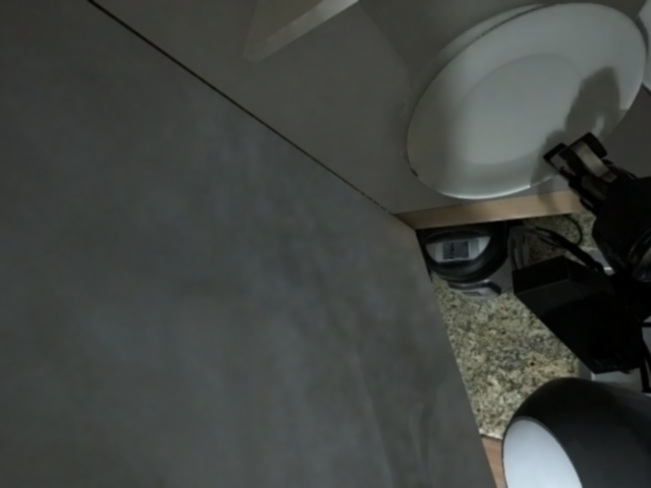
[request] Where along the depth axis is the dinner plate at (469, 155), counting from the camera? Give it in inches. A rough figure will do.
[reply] 20 inches
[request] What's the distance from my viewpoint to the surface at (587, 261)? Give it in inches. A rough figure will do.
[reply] 12 inches
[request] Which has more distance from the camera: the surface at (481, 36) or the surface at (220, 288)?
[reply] the surface at (481, 36)
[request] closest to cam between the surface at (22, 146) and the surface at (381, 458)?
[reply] the surface at (22, 146)
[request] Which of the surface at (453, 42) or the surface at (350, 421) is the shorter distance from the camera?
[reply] the surface at (350, 421)
